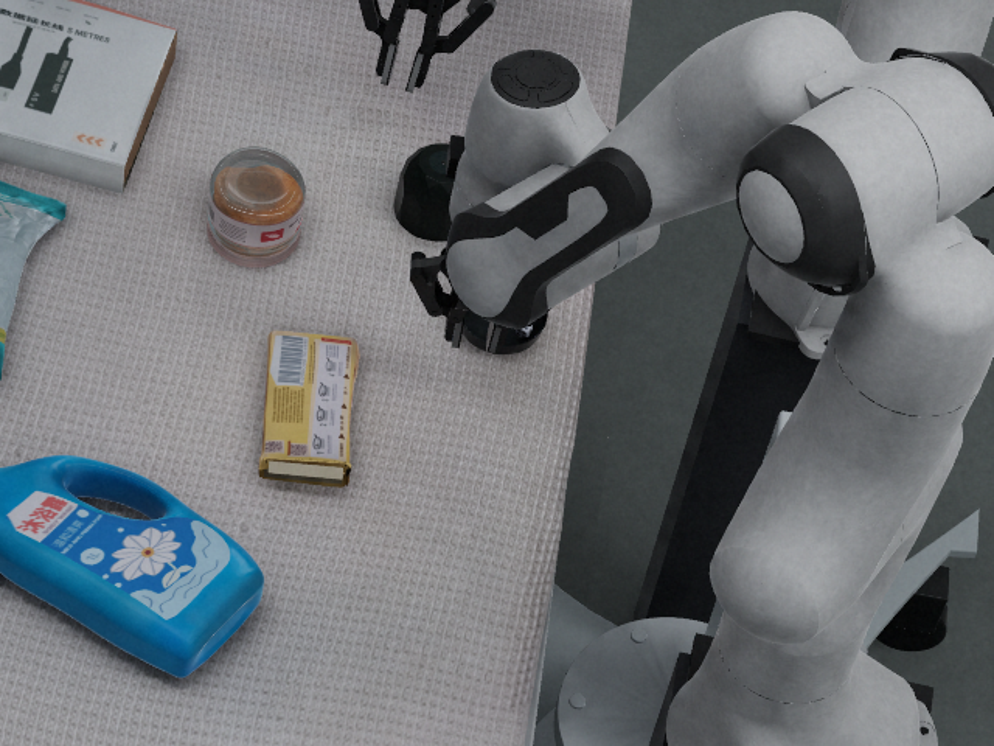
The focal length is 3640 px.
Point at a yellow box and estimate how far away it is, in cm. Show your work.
Location: (322, 423)
Opposite edges: (264, 405), (350, 412)
Span in pixels = √((350 - 264)² + (412 - 405)²) = 86 px
Real span ≈ 7.4 cm
Distance from the camera = focal length · real span / span in pixels = 3640 · 7.4 / 86 = 313.2 cm
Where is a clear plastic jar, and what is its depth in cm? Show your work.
Location: (267, 190)
Opposite edges: (257, 146), (257, 256)
Span in pixels = 256 - 146 = 110 px
Real span ≈ 9.7 cm
Distance from the camera = focal length · real span / span in pixels = 3640 · 9.7 / 110 = 321.0 cm
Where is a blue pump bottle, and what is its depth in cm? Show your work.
Location: (129, 583)
Opposite edges: (77, 621), (160, 486)
Span in pixels = √((160 - 77)² + (621 - 486)²) = 158 px
Real span ≈ 13.3 cm
Distance from the camera = focal length · real span / span in pixels = 3640 · 13.3 / 158 = 306.4 cm
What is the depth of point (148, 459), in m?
3.058
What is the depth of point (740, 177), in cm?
245.4
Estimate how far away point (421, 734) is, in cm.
293.2
